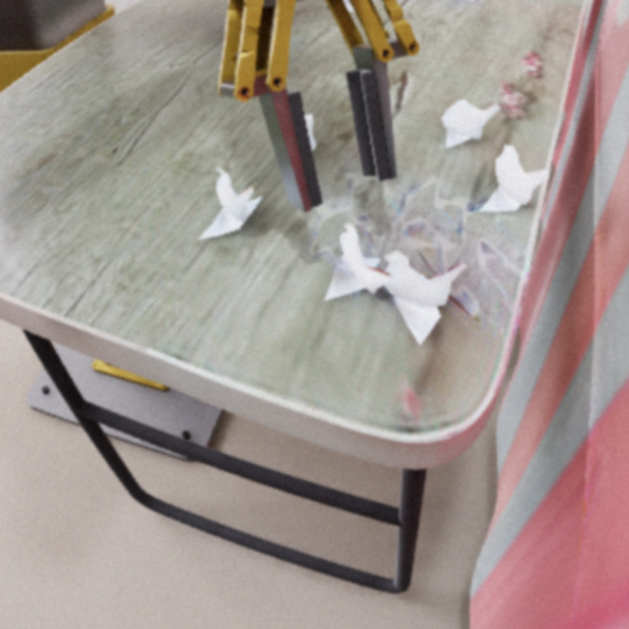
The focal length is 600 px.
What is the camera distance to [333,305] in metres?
0.370

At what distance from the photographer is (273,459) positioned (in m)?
1.116

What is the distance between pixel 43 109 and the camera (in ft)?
1.855

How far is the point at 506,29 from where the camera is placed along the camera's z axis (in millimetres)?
657

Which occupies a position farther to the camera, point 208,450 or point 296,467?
point 296,467

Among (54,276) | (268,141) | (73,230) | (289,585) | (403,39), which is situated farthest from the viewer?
(289,585)

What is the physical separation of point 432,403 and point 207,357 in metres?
0.132

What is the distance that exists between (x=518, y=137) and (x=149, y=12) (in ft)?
1.746

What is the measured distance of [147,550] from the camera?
1.006 meters

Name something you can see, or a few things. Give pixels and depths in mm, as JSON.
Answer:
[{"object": "paper crane", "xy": [362, 274], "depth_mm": 370}]

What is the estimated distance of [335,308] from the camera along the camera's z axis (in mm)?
368

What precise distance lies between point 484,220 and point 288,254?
14.3 cm

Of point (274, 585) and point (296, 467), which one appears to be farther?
point (296, 467)

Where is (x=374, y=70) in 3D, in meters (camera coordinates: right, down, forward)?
(0.030, -0.138, 0.320)

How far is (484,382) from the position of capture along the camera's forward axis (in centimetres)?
32.7

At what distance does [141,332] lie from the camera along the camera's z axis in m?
0.364

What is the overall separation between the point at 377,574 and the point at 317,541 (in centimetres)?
12.1

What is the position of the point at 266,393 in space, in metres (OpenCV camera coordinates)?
(-0.027, 0.043, 0.331)
